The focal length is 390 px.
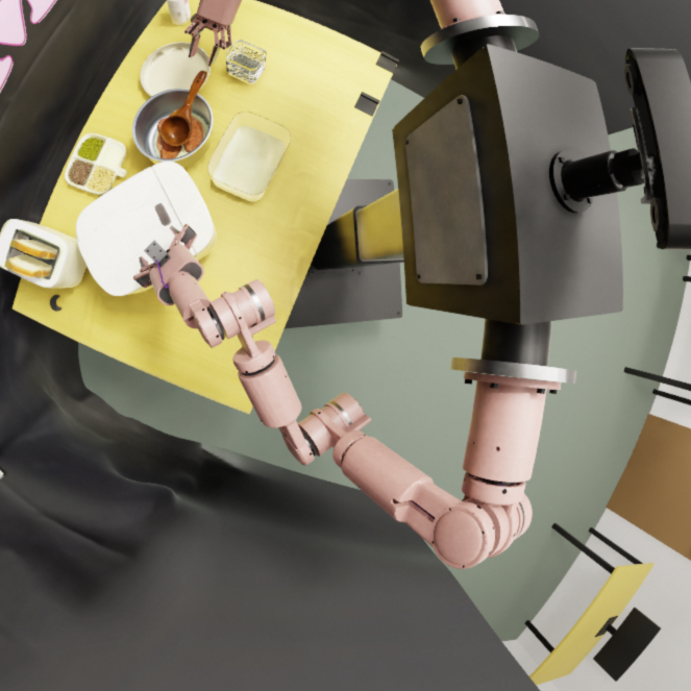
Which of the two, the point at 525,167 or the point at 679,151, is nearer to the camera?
the point at 679,151

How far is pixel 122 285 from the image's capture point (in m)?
0.751

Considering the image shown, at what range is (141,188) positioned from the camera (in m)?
0.724

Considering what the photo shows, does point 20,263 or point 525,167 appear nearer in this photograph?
point 525,167

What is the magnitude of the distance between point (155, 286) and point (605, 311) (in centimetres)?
64.0

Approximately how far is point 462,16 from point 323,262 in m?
0.957

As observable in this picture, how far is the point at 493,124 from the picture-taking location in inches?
12.90

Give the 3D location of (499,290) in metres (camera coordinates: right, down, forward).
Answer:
(0.158, -0.055, 0.374)

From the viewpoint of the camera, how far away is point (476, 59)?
0.319 meters

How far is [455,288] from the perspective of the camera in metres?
0.459

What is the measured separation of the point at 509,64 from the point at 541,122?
0.230ft

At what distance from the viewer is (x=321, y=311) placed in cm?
148.9

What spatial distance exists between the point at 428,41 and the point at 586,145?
0.753 feet

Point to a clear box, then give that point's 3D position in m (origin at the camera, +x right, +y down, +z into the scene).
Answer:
[258, 121], at (-0.213, -0.571, 0.862)

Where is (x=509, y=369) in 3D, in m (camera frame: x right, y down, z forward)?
(0.178, 0.027, 0.398)

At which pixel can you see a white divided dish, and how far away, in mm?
(109, 154), 840 mm

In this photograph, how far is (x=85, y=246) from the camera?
0.712 metres

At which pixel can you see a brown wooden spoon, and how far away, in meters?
(176,132), 0.851 meters

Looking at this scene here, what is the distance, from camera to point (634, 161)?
0.246m

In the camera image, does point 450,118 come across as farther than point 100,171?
No
